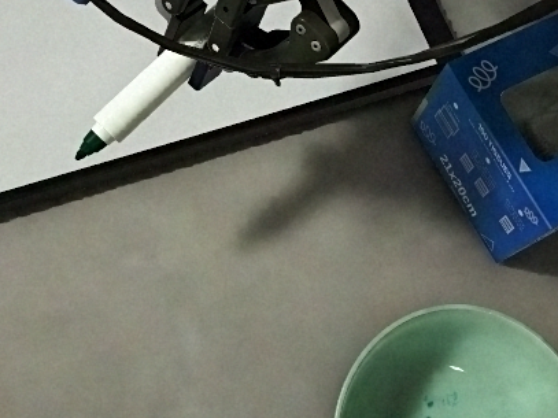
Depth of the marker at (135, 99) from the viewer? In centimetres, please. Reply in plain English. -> It's 39.0cm away.
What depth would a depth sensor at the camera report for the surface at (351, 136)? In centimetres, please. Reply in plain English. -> 53.9cm.
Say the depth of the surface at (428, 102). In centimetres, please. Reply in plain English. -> 50.5cm, roughly.
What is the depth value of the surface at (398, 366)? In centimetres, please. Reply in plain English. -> That's 47.6cm.
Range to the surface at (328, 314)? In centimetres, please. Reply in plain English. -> 50.1cm, roughly.
